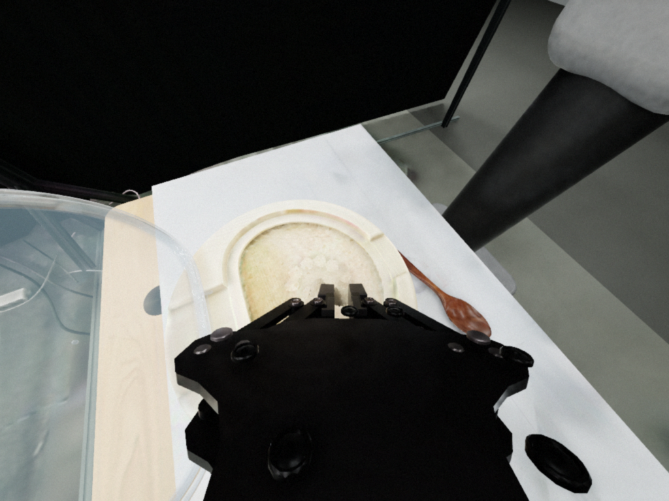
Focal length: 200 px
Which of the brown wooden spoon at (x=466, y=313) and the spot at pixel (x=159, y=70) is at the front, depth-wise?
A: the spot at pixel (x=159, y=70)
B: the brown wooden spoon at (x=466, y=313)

B

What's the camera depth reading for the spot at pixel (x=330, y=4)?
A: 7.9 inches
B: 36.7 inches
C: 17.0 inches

B

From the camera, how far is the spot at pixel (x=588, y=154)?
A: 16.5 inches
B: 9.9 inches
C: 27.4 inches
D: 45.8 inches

B

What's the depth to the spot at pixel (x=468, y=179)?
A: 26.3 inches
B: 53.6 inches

B

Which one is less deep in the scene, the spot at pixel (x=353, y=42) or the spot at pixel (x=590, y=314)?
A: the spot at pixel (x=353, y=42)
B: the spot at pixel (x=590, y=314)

B

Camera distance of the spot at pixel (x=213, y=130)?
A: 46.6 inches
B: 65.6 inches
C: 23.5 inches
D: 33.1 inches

A

